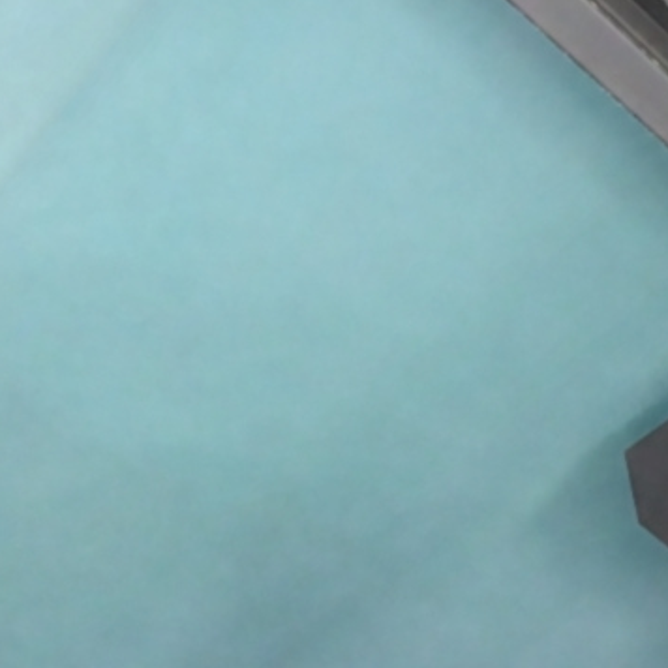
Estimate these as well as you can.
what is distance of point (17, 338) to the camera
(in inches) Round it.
Approximately 8 in.
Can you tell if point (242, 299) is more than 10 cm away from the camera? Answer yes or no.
Yes.
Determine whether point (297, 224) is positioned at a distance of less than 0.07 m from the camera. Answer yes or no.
No.
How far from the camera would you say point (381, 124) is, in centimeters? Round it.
About 17 cm.
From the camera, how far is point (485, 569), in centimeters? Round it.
22 cm or so.
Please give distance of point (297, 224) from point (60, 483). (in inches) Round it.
Roughly 3 in in a straight line.
